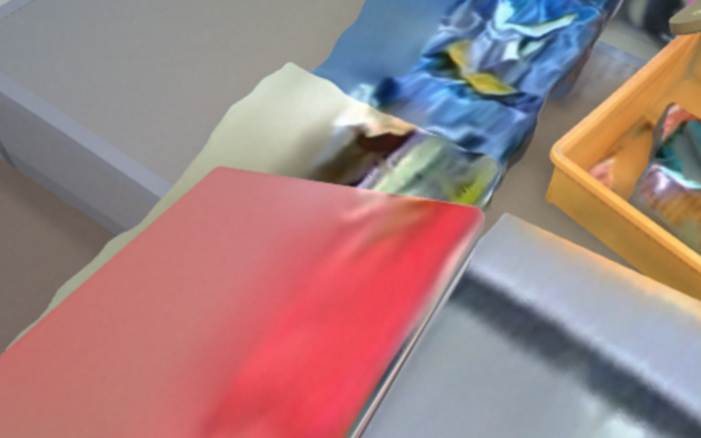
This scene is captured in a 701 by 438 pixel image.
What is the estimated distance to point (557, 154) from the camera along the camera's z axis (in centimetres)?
68.2

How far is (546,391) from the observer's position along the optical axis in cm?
56.4

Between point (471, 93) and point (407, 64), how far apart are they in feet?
0.29

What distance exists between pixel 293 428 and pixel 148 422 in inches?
3.78

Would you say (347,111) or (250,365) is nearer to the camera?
(250,365)

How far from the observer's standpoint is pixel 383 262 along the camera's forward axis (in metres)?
0.51

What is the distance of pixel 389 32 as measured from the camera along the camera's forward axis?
2.720 feet

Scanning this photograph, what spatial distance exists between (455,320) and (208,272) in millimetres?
241

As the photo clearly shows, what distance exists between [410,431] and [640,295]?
0.27 meters

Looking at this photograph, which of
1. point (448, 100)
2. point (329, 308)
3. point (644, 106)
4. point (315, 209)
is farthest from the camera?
point (644, 106)

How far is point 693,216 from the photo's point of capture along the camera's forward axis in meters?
0.69

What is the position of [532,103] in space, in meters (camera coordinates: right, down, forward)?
(0.222, -0.141, 0.781)

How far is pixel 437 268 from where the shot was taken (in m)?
0.52

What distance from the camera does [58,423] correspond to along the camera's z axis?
411 mm

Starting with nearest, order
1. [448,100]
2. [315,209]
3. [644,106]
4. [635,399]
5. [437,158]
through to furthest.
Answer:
[315,209] < [635,399] < [437,158] < [448,100] < [644,106]

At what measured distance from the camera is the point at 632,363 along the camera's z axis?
58.6 cm

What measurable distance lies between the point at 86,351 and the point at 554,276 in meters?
0.43

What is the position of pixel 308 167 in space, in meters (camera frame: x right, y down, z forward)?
(-0.044, -0.054, 0.665)

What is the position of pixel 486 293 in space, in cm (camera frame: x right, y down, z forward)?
(13.2, 7.2, 61.6)

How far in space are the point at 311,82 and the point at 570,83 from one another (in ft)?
1.14

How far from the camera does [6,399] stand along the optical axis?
415 mm

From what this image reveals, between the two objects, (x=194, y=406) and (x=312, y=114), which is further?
(x=312, y=114)

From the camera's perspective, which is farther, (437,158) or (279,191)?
(437,158)
